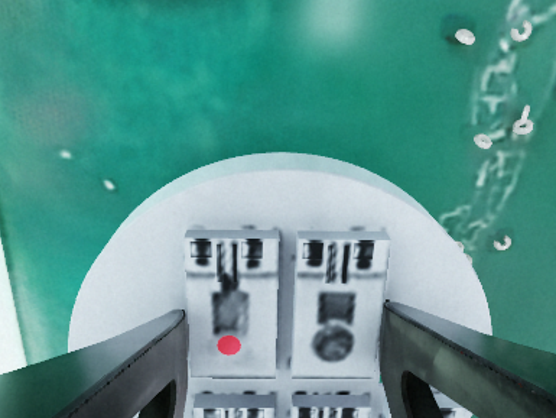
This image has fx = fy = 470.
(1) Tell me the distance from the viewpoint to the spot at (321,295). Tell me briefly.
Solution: Its depth is about 104mm.
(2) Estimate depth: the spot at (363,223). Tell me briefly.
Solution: 104mm, roughly.
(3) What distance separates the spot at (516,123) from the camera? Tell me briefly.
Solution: Its depth is about 161mm.
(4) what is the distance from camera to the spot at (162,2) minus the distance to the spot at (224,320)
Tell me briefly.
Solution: About 43mm further away.
